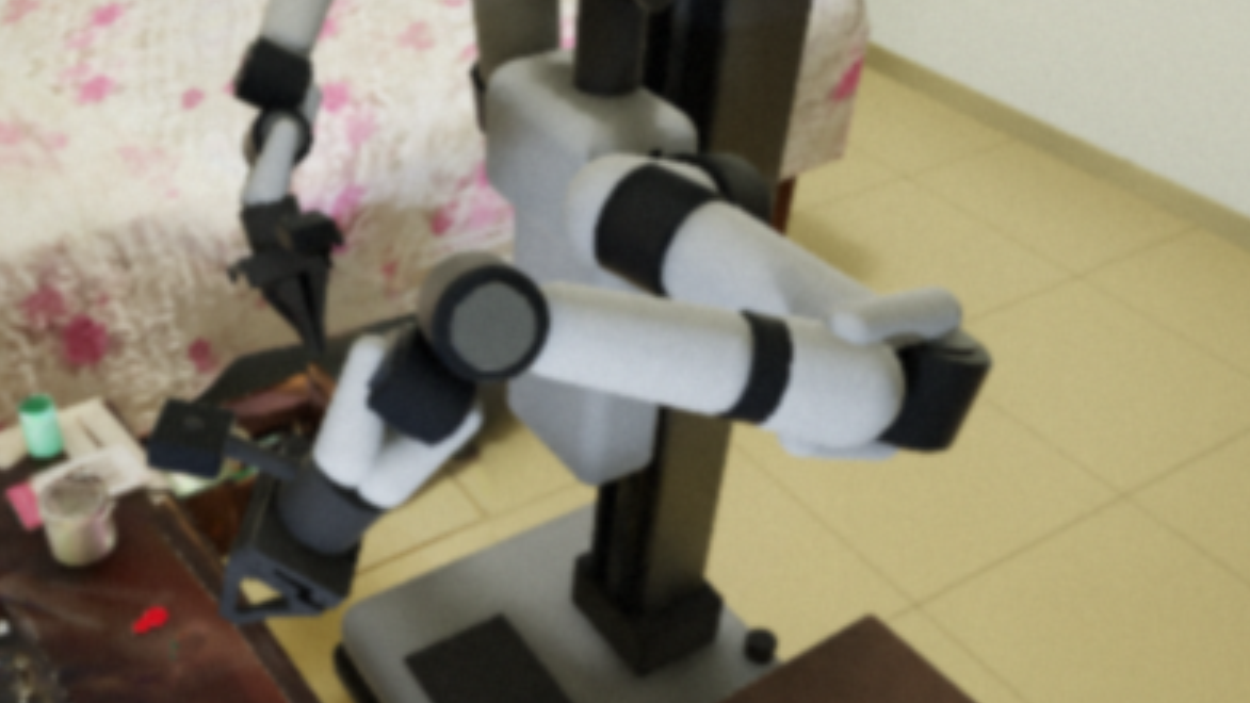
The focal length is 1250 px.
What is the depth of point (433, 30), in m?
1.881
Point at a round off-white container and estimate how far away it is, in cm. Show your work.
Location: (103, 541)
Edges: (51, 548), (114, 531)
Apparent span = sqrt((114 - 51)**2 + (548 - 531)**2) = 65 px
Physical span ~ 4.8 cm
Distance = focal length * physical span / apparent span = 1250 * 4.8 / 65 = 92.3 cm
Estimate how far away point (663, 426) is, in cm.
135.1
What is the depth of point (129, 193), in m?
1.533
